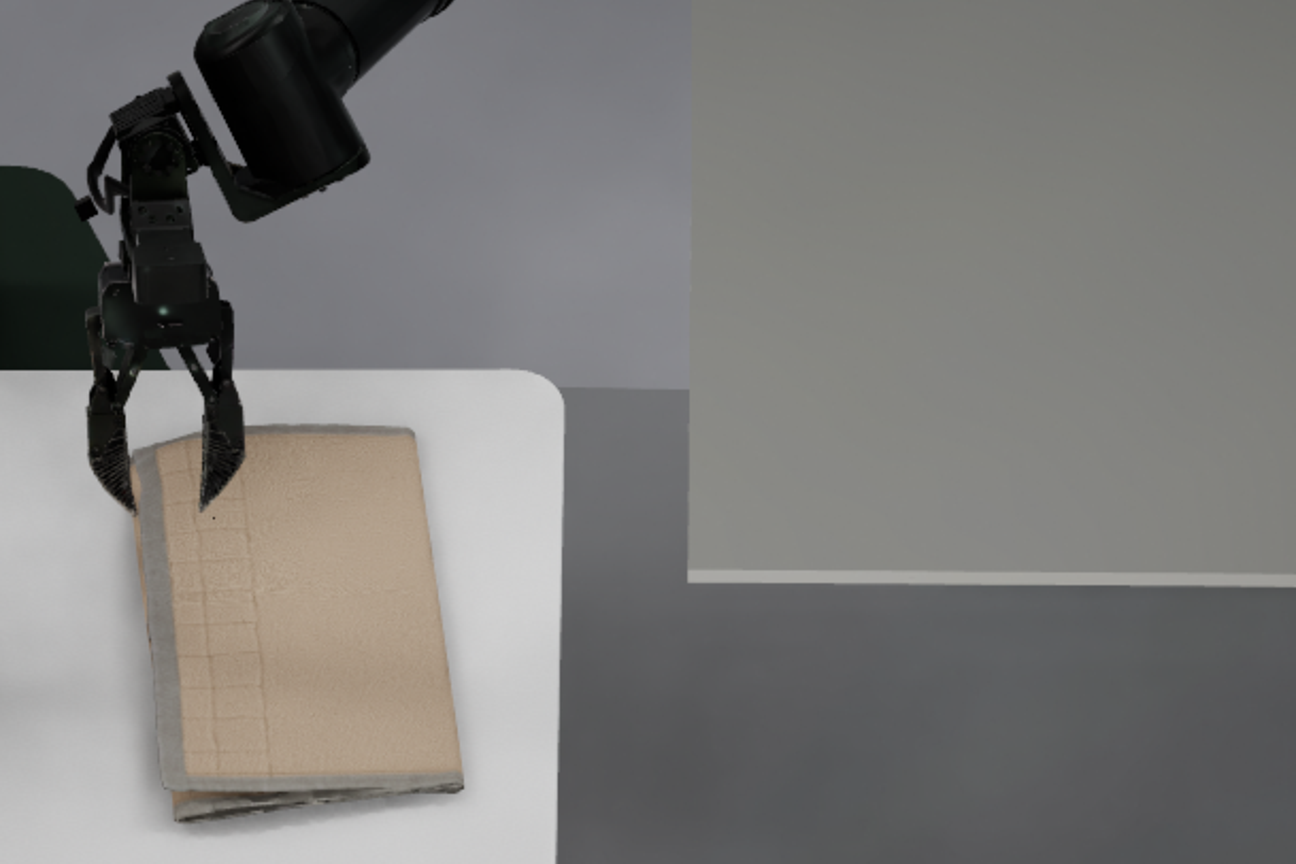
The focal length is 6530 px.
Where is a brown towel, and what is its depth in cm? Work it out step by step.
Location: (286, 618)
Edges: (146, 632), (438, 599)
Apparent span = √((438 - 146)² + (632 - 599)²) = 294 px
Physical span ≈ 20.5 cm
Depth = focal length · physical span / apparent span = 6530 · 20.5 / 294 = 455.3 cm
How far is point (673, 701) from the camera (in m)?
5.519
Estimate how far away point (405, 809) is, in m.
4.413
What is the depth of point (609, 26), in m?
6.075
